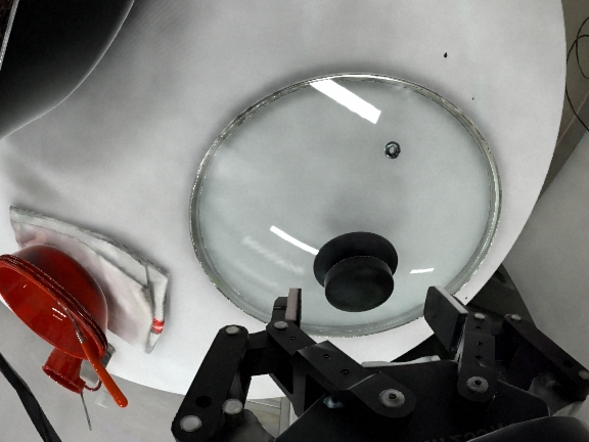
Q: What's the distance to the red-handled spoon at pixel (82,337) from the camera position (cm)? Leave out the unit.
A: 25.0
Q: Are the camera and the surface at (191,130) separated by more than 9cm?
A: yes
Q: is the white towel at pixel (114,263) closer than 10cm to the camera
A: no
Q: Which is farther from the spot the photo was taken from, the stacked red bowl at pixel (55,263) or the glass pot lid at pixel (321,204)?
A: stacked red bowl
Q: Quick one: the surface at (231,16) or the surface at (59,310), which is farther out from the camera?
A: surface at (59,310)
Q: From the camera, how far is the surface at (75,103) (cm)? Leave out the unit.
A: 16.5
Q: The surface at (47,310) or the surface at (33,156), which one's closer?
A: surface at (33,156)
